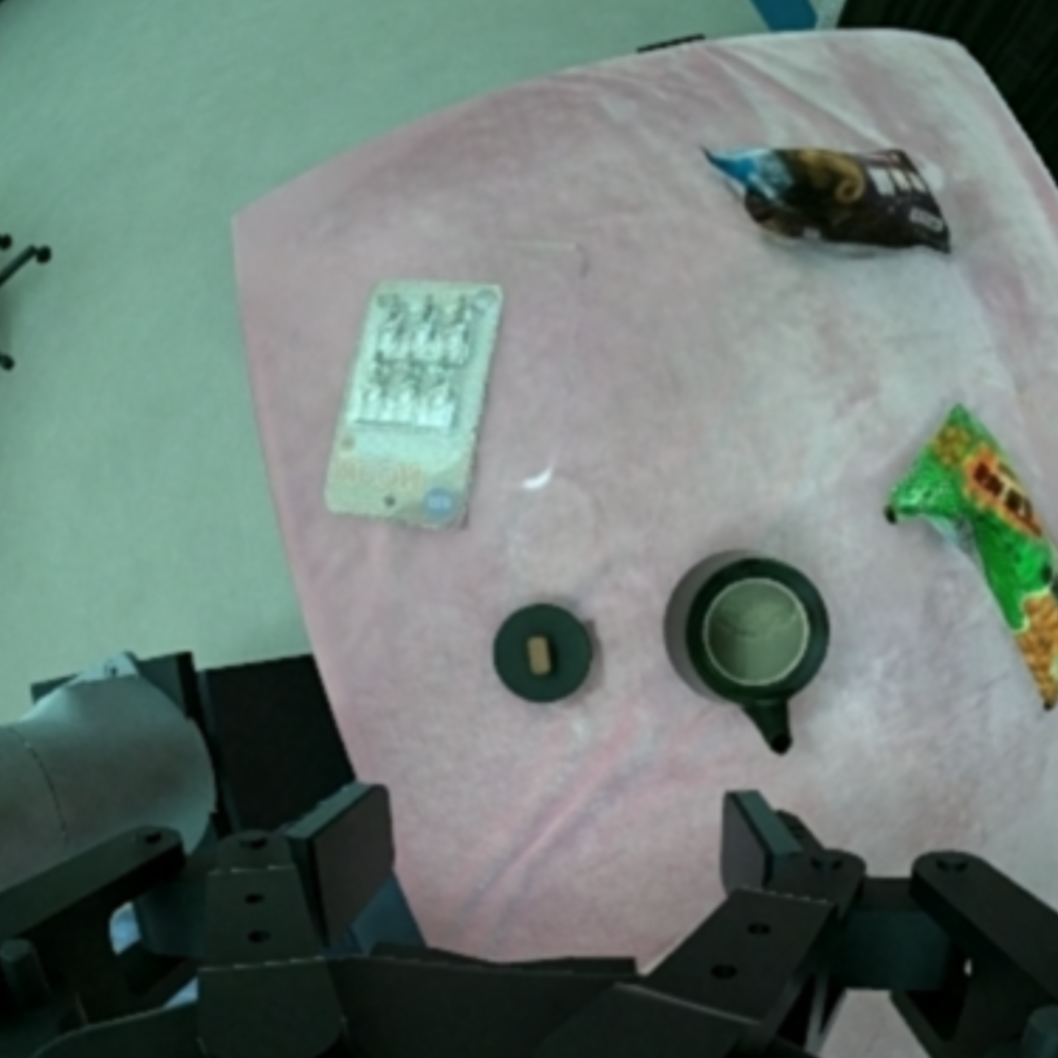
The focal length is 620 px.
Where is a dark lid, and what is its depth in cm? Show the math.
Position in the image: (534, 658)
Edges: (493, 653), (592, 653)
Span in pixels = 592 - 493 = 99 px
True span ≈ 6.0 cm
Distance = focal length · true span / span in pixels = 620 · 6.0 / 99 = 37.6 cm
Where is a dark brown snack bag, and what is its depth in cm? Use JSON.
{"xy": [777, 179], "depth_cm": 35.4}
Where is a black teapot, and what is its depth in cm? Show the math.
Position in the image: (737, 599)
Edges: (679, 581), (811, 679)
Span in pixels = √((811 - 679)² + (679 - 581)²) = 164 px
True span ≈ 9.5 cm
Distance = focal length · true span / span in pixels = 620 · 9.5 / 164 = 35.9 cm
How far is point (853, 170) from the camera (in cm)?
34.0
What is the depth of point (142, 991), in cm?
6.0
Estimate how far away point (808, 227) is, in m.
0.37
